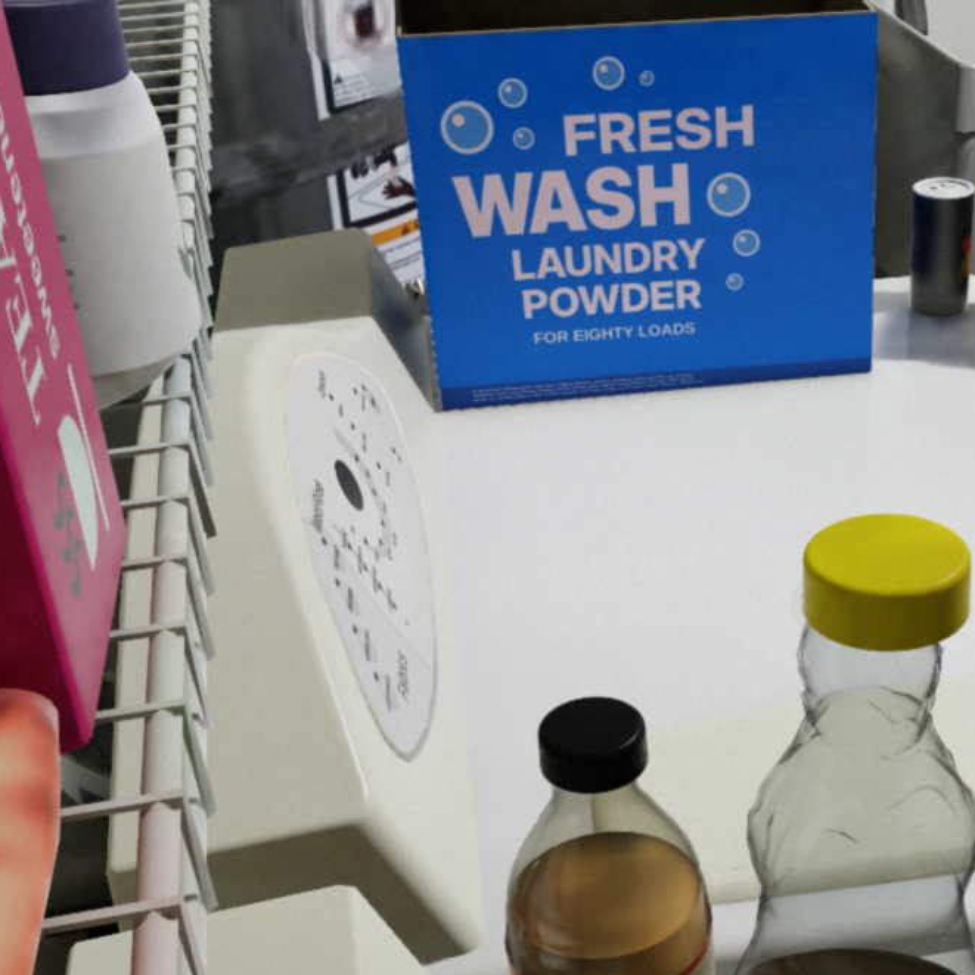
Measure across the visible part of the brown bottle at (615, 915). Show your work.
Actual size ≈ 6.2 cm
Opposite edges: (505, 921), (710, 911)
Size in pixels = √((710 - 505)² + (921 - 911)²) = 205 px
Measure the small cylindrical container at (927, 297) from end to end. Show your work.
Actual size ≈ 9.6 cm
Opposite edges: (938, 316), (944, 177)
Size in pixels = √((944 - 938)² + (316 - 177)²) = 139 px
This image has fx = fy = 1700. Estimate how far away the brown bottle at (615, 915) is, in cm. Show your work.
Depth = focal length × actual size / size in pixels = 1700 × 6.2 / 205 = 51.4 cm
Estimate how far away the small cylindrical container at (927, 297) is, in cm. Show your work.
Depth = focal length × actual size / size in pixels = 1700 × 9.6 / 139 = 117.4 cm
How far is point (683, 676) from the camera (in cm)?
82.0
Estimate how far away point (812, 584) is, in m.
0.436
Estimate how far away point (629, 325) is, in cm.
107.2
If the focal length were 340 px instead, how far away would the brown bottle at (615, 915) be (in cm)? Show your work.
Depth = focal length × actual size / size in pixels = 340 × 6.2 / 205 = 10.3 cm
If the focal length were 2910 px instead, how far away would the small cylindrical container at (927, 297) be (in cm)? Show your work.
Depth = focal length × actual size / size in pixels = 2910 × 9.6 / 139 = 201.0 cm
